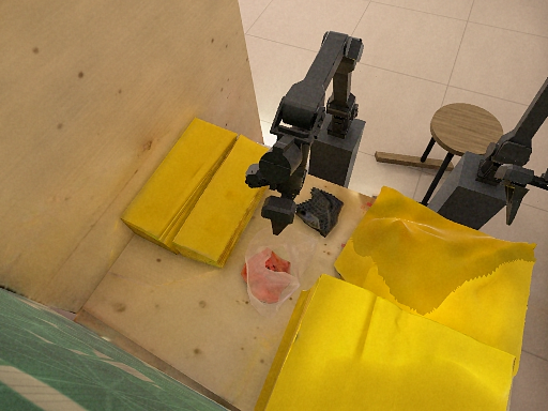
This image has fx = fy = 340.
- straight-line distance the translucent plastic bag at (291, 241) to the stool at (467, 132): 837 mm
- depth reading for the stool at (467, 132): 1235 mm
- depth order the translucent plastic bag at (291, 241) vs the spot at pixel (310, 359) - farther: the translucent plastic bag at (291, 241)
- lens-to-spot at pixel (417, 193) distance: 1463 mm
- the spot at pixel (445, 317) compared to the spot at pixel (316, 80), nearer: the spot at pixel (316, 80)
